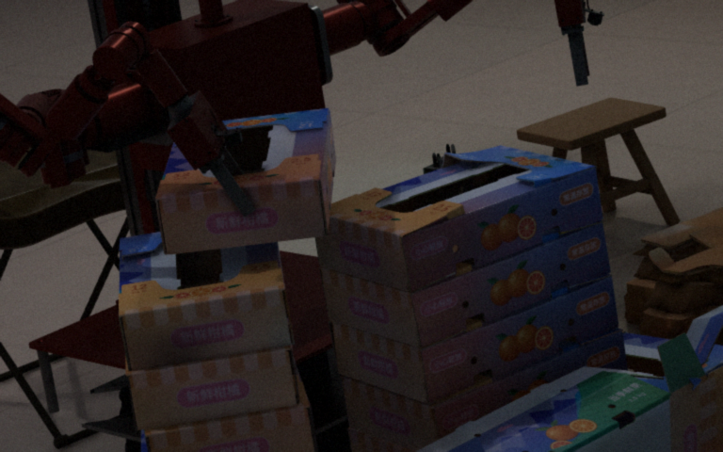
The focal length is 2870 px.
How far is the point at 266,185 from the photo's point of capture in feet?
14.212

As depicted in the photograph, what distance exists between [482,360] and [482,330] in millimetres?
49

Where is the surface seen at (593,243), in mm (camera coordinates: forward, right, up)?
(4671, 377, -28)

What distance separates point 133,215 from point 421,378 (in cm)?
93.0

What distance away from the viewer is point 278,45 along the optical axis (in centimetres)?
496.6

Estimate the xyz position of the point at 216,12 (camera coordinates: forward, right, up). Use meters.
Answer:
(4.943, -0.250, 0.367)

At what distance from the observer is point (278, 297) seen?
4.286 metres

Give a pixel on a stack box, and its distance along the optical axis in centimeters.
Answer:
(191, 399), 431.2 centimeters

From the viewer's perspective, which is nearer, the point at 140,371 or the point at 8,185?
the point at 140,371

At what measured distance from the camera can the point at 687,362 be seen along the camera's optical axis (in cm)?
452.7

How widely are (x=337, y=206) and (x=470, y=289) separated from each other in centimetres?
27.1

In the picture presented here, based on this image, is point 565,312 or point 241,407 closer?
point 241,407

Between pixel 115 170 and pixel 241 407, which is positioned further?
pixel 115 170

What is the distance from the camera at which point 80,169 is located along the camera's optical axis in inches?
186.63

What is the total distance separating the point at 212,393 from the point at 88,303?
1.492 meters

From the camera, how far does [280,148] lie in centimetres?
451.6

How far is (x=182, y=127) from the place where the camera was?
4257mm

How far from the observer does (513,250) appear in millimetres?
4574
